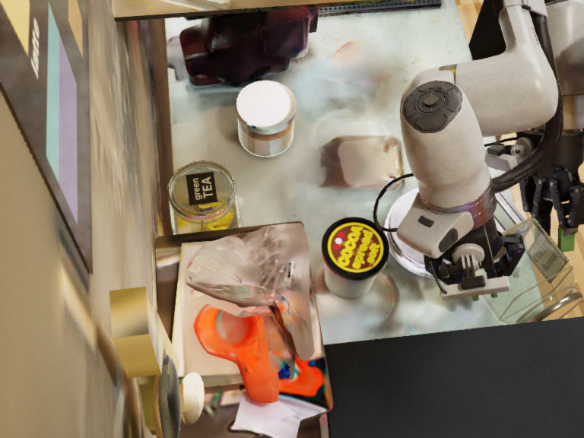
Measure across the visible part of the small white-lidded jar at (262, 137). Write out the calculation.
Actual size: about 8.8 cm
Edge pixels: (239, 138), (292, 137)
Size in the image = sqrt((292 - 239)^2 + (138 - 137)^2) = 53 px
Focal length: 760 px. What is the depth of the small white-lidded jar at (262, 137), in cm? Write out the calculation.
Distance = focal length * actual size / size in the image = 760 * 8.8 / 53 = 126.2 cm
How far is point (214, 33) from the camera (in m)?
1.27
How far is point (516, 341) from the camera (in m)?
1.02
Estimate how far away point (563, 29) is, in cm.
102.9
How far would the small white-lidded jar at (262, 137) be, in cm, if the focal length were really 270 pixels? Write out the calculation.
Distance = focal length * actual size / size in the image = 270 * 8.8 / 53 = 44.8 cm
